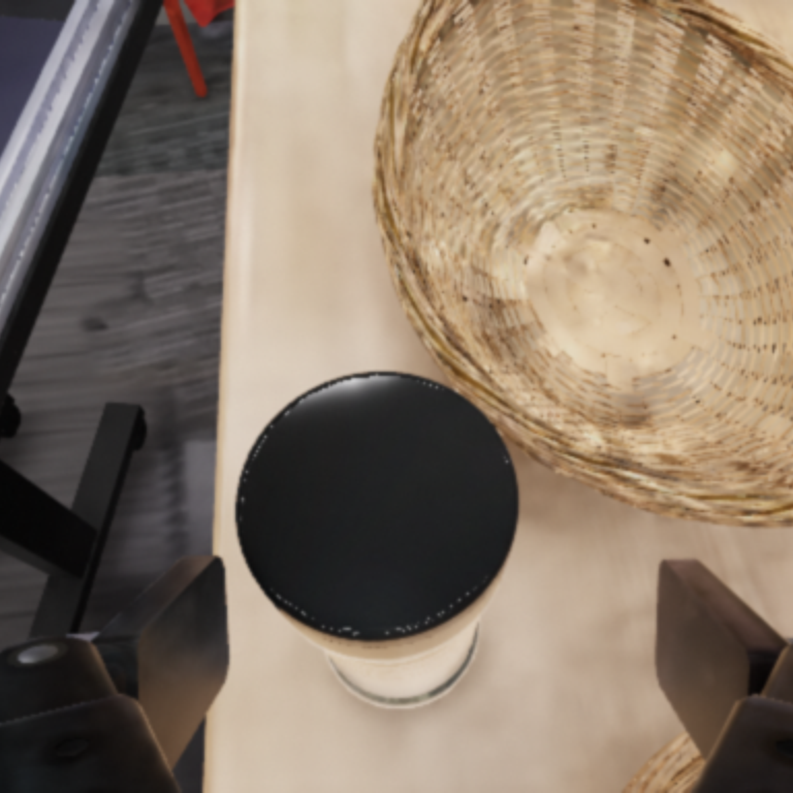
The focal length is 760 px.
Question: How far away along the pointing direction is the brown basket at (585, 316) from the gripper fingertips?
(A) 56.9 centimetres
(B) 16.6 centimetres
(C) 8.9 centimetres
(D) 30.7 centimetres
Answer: B

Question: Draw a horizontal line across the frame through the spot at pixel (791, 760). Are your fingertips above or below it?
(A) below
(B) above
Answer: B

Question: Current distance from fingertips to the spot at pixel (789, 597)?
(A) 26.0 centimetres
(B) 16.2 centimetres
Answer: B

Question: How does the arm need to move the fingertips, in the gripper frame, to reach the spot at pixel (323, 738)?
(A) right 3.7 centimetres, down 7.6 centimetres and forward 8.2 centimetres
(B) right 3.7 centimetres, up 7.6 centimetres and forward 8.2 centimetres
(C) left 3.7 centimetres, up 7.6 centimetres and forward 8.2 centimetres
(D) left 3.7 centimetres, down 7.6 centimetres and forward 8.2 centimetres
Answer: D

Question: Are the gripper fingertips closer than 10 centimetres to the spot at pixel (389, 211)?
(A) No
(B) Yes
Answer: A

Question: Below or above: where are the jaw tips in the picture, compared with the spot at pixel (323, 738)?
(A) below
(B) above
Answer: B

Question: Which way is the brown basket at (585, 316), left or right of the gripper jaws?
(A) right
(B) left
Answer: A

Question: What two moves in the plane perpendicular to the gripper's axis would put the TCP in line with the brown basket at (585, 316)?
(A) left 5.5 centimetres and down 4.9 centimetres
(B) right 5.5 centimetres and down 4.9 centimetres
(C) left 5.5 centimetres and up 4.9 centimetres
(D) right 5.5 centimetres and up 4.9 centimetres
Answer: D

